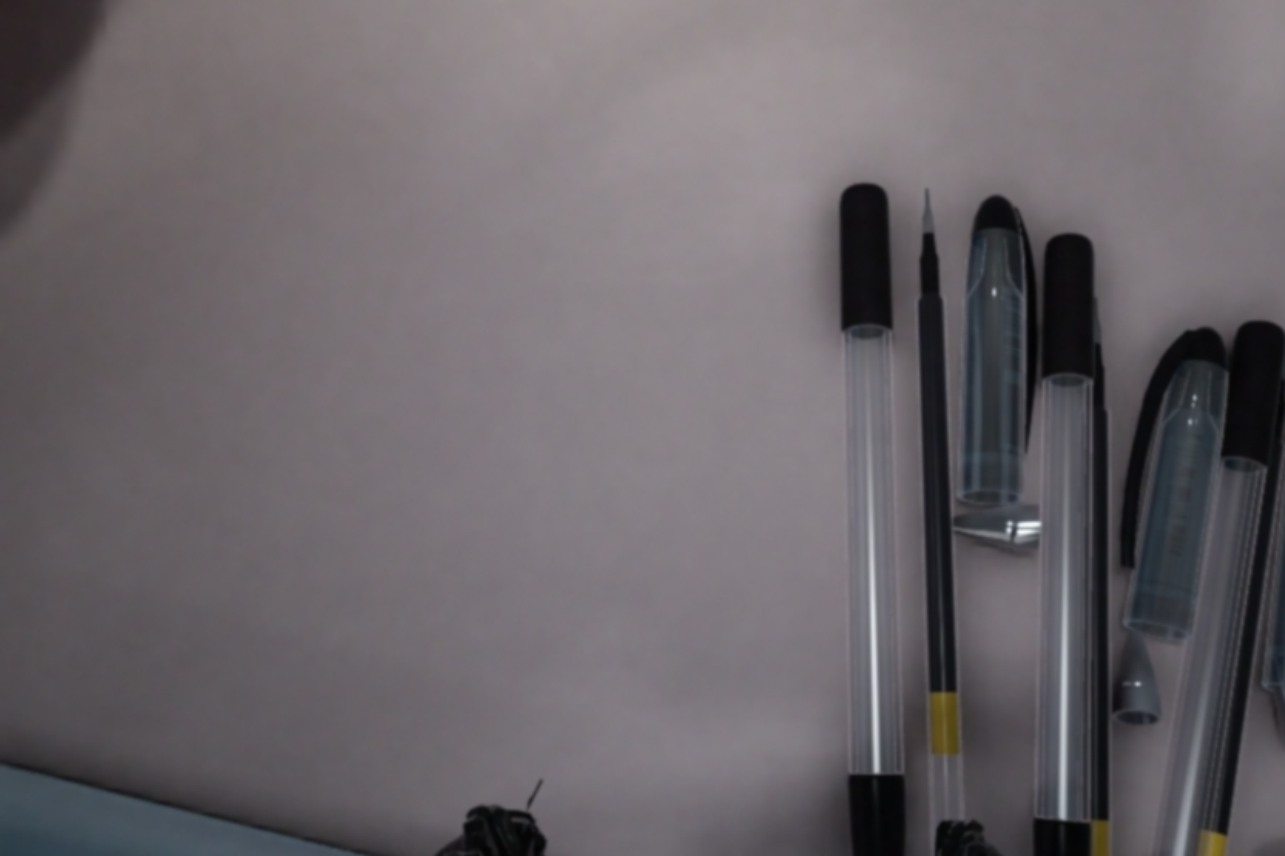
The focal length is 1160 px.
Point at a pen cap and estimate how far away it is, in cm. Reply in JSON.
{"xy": [1165, 563], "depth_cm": 20.2}
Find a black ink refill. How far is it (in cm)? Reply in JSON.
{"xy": [940, 540], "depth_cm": 20.4}
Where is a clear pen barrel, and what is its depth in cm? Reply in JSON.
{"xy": [863, 327], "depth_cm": 20.9}
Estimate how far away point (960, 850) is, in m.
0.085
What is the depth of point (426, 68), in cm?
22.2
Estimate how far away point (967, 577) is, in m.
0.209
